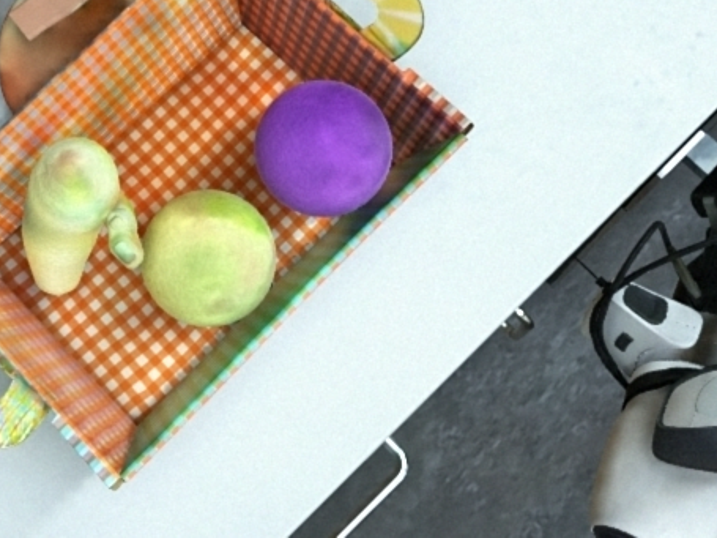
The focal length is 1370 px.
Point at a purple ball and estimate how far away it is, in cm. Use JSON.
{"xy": [308, 156], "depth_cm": 71.3}
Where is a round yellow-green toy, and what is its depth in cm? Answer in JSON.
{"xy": [224, 257], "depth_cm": 71.3}
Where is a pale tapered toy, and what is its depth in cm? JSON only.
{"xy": [60, 202], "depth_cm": 69.1}
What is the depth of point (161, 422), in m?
0.73
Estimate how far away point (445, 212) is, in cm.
81.5
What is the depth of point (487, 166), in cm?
81.9
